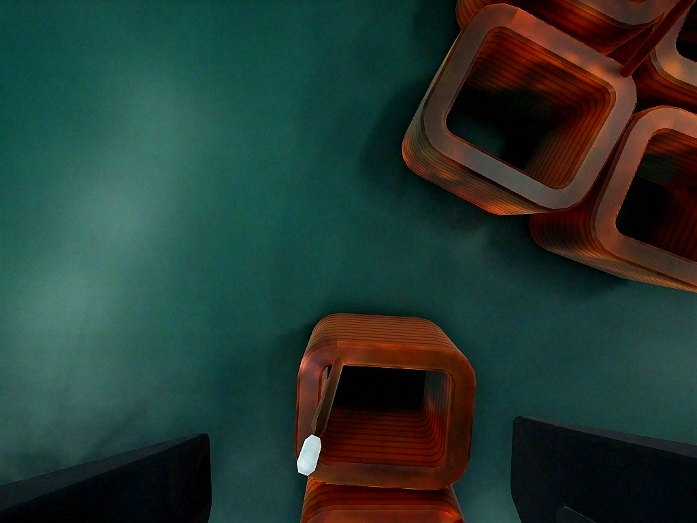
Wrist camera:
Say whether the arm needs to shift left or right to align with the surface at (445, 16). right
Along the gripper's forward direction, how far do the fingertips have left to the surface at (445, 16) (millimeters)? approx. 21 millimeters
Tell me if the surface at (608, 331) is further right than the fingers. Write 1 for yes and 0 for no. 1
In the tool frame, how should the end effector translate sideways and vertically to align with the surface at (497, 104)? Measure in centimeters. 2.9 centimeters to the right; 6.6 centimeters up
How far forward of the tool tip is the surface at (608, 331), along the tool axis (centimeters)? approx. 2.1 centimeters
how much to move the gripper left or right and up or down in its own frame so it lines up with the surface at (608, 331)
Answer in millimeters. 55 millimeters to the right; 17 millimeters up
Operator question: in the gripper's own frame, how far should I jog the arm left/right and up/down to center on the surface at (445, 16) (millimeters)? 18 millimeters to the right; 83 millimeters up
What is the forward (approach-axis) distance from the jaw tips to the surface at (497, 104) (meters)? approx. 0.021 meters
